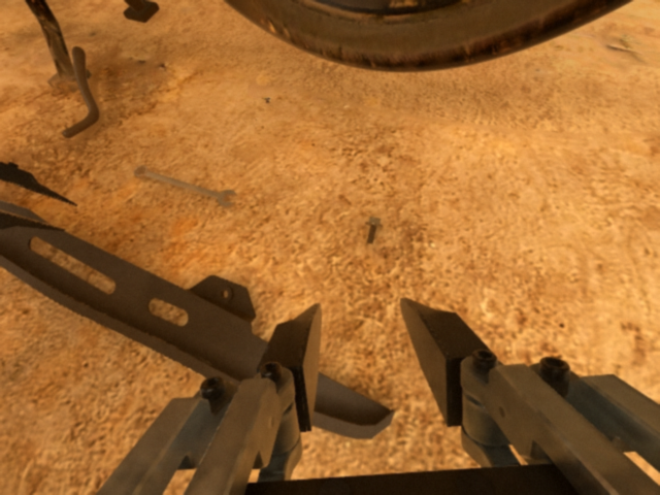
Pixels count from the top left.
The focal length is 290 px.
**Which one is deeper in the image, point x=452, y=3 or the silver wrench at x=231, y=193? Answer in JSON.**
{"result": "silver wrench at x=231, y=193"}

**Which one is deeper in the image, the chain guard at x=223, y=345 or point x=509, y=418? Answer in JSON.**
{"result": "chain guard at x=223, y=345"}

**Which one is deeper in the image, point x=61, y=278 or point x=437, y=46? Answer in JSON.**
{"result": "point x=61, y=278"}

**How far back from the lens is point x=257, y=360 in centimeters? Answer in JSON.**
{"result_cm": 25.3}

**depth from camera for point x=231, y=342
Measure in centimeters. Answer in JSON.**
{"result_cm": 25.9}

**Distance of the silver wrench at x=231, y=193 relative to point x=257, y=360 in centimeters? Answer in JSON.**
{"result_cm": 19.3}

